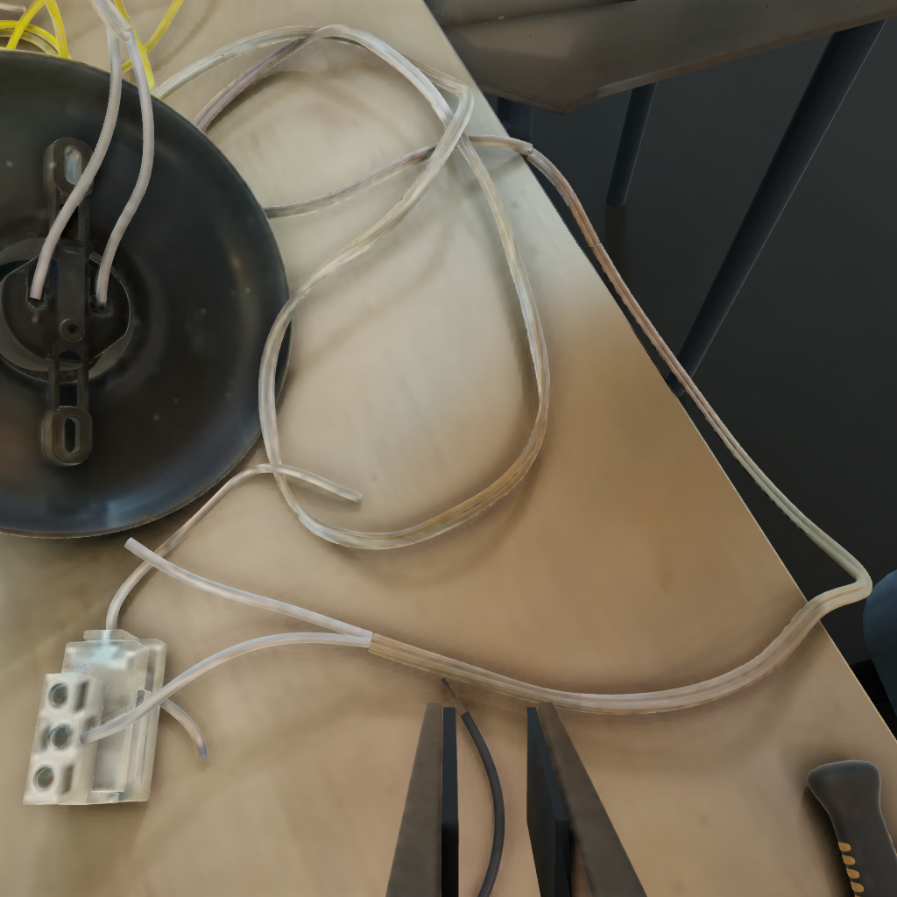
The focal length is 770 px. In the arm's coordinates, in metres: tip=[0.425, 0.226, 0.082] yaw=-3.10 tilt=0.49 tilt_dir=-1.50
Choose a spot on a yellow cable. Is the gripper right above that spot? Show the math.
Yellow cable: at (60, 41)
Where the gripper would land: (485, 768)
Error right in the image ≈ -0.151 m
Error up in the image ≈ 0.243 m
Image right, in the arm's axes = (cos(yaw), sin(yaw)) = (cos(-3.10), sin(-3.10)) = (-0.999, -0.042)
Image up, in the arm's axes = (-sin(yaw), cos(yaw)) = (0.042, -0.999)
Move = error right · image right + error up · image up = -0.151 · (-0.999, -0.042) + 0.243 · (0.042, -0.999) = (0.161, -0.236) m
New position = tip + move = (0.425, 0.226) + (0.161, -0.236) = (0.586, -0.010) m
Distance to move = √(0.161² + (-0.236)²) = 0.286 m
Lined up (within 0.02 m)? 0.286 ≥ 0.02, so no
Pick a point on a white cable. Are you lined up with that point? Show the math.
White cable: at (730, 685)
Where the gripper would land: (485, 768)
Error right in the image ≈ 0.069 m
Error up in the image ≈ 0.021 m
Image right, in the arm's axes = (cos(yaw), sin(yaw)) = (cos(-3.10), sin(-3.10)) = (-0.999, -0.042)
Image up, in the arm's axes = (-sin(yaw), cos(yaw)) = (0.042, -0.999)
Move = error right · image right + error up · image up = 0.069 · (-0.999, -0.042) + 0.021 · (0.042, -0.999) = (-0.068, -0.024) m
New position = tip + move = (0.425, 0.226) + (-0.068, -0.024) = (0.357, 0.202) m
Distance to move = √((-0.068)² + (-0.024)²) = 0.072 m
Lined up (within 0.02 m)? 0.072 ≥ 0.02, so no
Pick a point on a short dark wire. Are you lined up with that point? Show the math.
Short dark wire: at (499, 845)
Where the gripper would land: (485, 768)
Error right in the image ≈ 0.003 m
Error up in the image ≈ -0.020 m
Image right, in the arm's axes = (cos(yaw), sin(yaw)) = (cos(-3.10), sin(-3.10)) = (-0.999, -0.042)
Image up, in the arm's axes = (-sin(yaw), cos(yaw)) = (0.042, -0.999)
Move = error right · image right + error up · image up = 0.003 · (-0.999, -0.042) + (-0.020) · (0.042, -0.999) = (-0.004, 0.020) m
New position = tip + move = (0.425, 0.226) + (-0.004, 0.020) = (0.421, 0.246) m
Distance to move = √((-0.004)² + 0.020²) = 0.02040 m
Lined up (within 0.02 m)? 0.02040 ≥ 0.02, so no
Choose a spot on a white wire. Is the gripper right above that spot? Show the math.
White wire: at (216, 497)
Where the gripper would land: (485, 768)
Error right in the image ≈ -0.089 m
Error up in the image ≈ 0.084 m
Image right, in the arm's axes = (cos(yaw), sin(yaw)) = (cos(-3.10), sin(-3.10)) = (-0.999, -0.042)
Image up, in the arm's axes = (-sin(yaw), cos(yaw)) = (0.042, -0.999)
Move = error right · image right + error up · image up = -0.089 · (-0.999, -0.042) + 0.084 · (0.042, -0.999) = (0.092, -0.080) m
New position = tip + move = (0.425, 0.226) + (0.092, -0.080) = (0.517, 0.146) m
Distance to move = √(0.092² + (-0.080)²) = 0.122 m
Lined up (within 0.02 m)? 0.122 ≥ 0.02, so no
